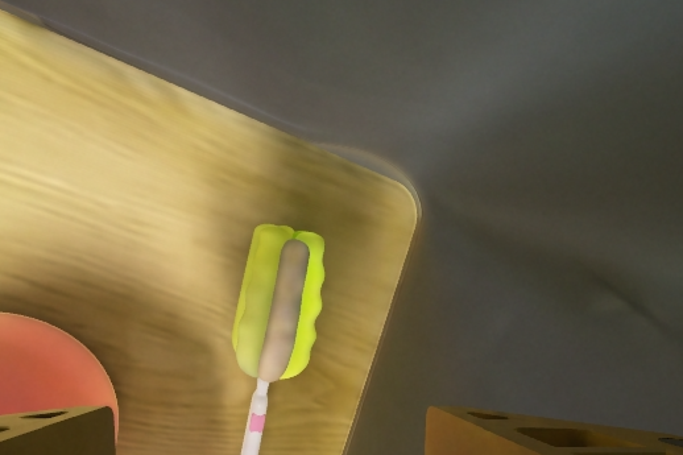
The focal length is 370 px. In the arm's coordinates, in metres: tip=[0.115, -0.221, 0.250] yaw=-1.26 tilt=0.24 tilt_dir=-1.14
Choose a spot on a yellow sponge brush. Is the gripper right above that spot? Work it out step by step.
Yellow sponge brush: pixel (272, 311)
Where the gripper would land: (220, 272)
Gap right in the picture ~ 0.028 m
Gap up in the picture ~ -0.016 m
Picture right, in the arm's axes = (cos(yaw), sin(yaw)) = (cos(-1.26), sin(-1.26)) = (0.306, -0.952)
Picture up, in the arm's axes = (-sin(yaw), cos(yaw)) = (0.952, 0.306)
Move = gap right * picture right + gap up * picture up = 0.028 * (0.306, -0.952) + (-0.016) * (0.952, 0.306) = (-0.007, -0.032) m
Target = tip + move = (0.115, -0.221) + (-0.007, -0.032) = (0.108, -0.253) m
Length of the move = sqrt((-0.007)**2 + (-0.032)**2) = 0.033 m
Lined up (within 0.02 m)? 0.033 >= 0.02, so no
